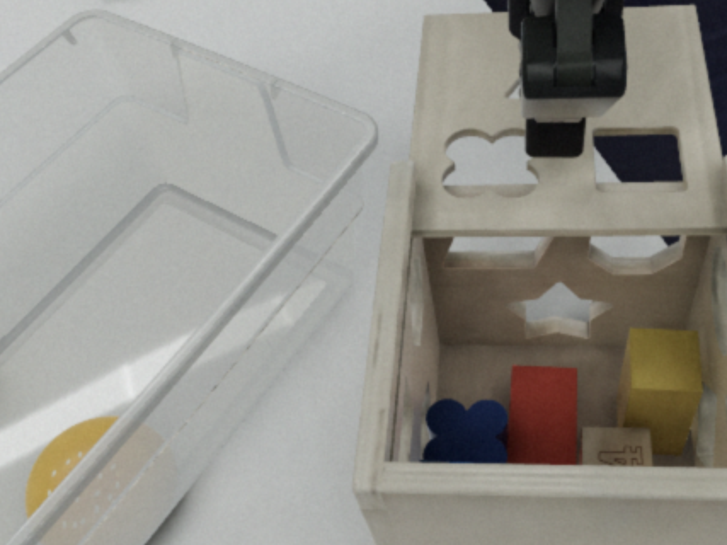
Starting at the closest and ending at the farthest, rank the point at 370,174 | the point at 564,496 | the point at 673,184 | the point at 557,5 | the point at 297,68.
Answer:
the point at 557,5 < the point at 564,496 < the point at 673,184 < the point at 370,174 < the point at 297,68

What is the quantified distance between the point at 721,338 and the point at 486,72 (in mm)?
154

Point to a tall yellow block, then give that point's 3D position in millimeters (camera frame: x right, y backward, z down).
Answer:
(673, 392), at (126, -351, 49)

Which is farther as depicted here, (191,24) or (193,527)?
(191,24)

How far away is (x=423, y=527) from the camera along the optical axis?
0.296m

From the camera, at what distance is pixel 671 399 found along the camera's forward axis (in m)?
0.355

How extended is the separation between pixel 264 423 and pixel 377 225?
0.136 m

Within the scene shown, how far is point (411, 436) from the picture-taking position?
0.343 metres

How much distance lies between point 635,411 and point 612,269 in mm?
63

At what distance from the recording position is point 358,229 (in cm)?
52.1

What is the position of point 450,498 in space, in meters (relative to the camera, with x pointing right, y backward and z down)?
(0.027, -0.273, 0.070)

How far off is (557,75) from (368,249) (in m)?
0.287

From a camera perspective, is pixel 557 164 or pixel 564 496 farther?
pixel 557 164

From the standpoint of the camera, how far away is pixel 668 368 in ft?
1.166

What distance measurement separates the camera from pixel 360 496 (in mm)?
278

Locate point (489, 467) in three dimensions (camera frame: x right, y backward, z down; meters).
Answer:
(0.039, -0.272, 0.060)

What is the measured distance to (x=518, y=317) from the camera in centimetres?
42.2

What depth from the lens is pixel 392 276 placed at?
12.61 inches
